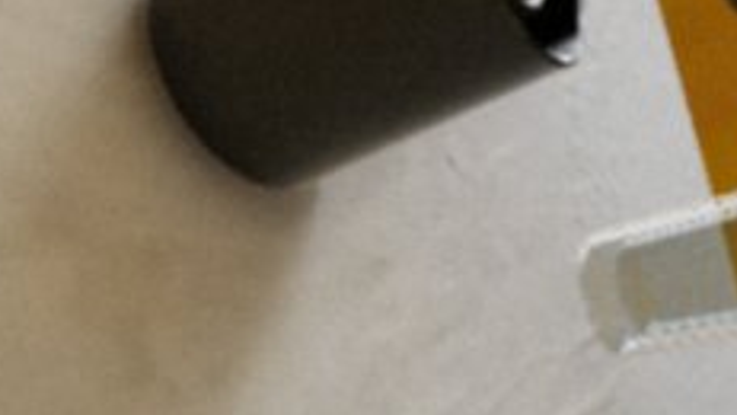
(1) Depth estimate for point column 177, row 158, please. Use a full sentence.
Solution: In this image, the depth of point column 177, row 158 is roughly 7.5 centimeters.
(2) Depth estimate for the black dropper cap @ column 451, row 17, please. Use a full sentence.
Solution: In this image, the depth of the black dropper cap @ column 451, row 17 is roughly 6.1 centimeters.
(3) Depth estimate for point column 684, row 49, please. Use a full sentence.
Solution: In this image, the depth of point column 684, row 49 is roughly 161.7 centimeters.
(4) Depth estimate for point column 591, row 346, please. Use a full sentence.
Solution: In this image, the depth of point column 591, row 346 is roughly 15.7 centimeters.
